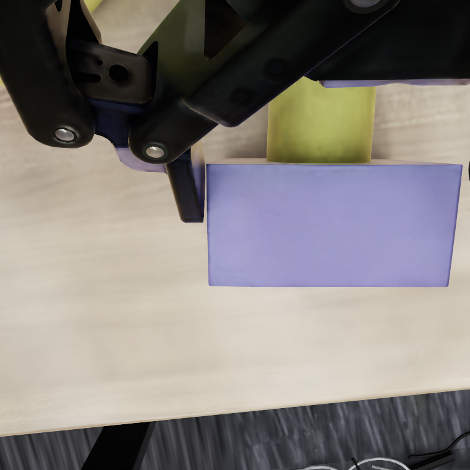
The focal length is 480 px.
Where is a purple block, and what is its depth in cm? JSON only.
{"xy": [251, 228], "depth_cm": 14.5}
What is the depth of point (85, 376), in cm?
24.3
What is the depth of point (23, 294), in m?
0.232
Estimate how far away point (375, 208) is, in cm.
14.3
